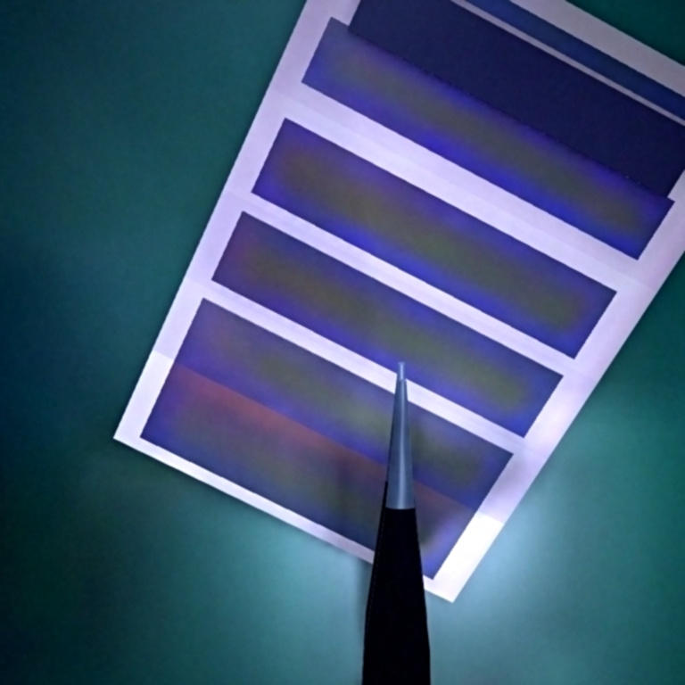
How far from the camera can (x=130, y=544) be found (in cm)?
13.5

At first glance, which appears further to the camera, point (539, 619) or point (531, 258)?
point (539, 619)

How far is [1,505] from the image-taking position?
0.442 feet

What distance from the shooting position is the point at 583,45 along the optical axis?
10.4 centimetres

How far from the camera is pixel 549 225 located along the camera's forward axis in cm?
11.2

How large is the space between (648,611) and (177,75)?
0.126 m

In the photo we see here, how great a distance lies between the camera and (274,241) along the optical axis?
0.115 m

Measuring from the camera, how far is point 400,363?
84 mm

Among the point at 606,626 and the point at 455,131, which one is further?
the point at 606,626

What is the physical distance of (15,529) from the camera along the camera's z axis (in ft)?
0.446

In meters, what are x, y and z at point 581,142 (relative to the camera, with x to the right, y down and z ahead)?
(0.036, -0.030, 0.107)

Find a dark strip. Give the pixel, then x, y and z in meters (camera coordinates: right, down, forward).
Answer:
(497, 75), at (0.023, -0.040, 0.105)

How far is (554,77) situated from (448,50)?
0.64 inches

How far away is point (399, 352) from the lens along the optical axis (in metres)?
0.119

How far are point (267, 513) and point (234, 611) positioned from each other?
2.3cm

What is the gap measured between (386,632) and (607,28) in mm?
90

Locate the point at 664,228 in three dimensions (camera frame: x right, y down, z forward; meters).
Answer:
(0.051, -0.018, 0.111)

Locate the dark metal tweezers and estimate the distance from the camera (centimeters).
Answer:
(388, 617), 8.8 centimeters

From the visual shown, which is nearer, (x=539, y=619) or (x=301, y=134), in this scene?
(x=301, y=134)
